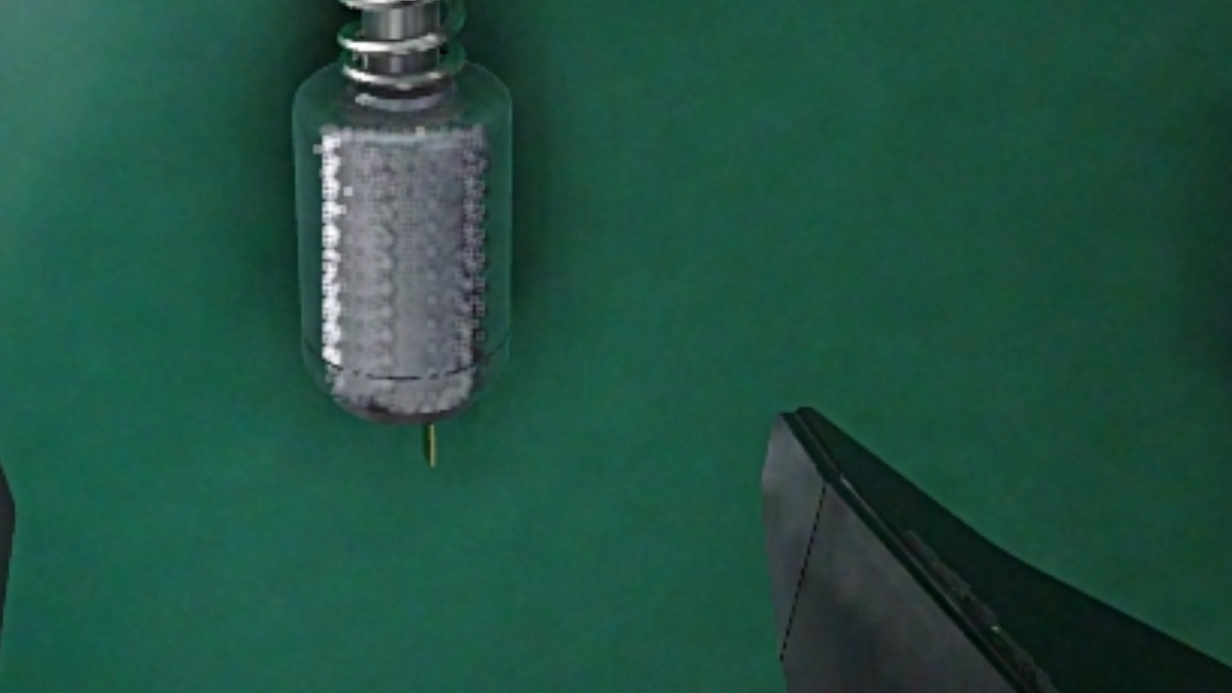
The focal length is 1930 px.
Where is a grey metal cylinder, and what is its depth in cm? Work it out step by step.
Position in the image: (411, 305)
Edges: (298, 263), (509, 263)
Span in the image = 509 − 298 = 211 px
Actual span ≈ 2.0 cm
Depth = focal length × actual span / span in the image = 1930 × 2.0 / 211 = 18.3 cm
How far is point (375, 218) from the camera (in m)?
0.18
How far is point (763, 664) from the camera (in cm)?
22.9
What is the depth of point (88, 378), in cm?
21.1
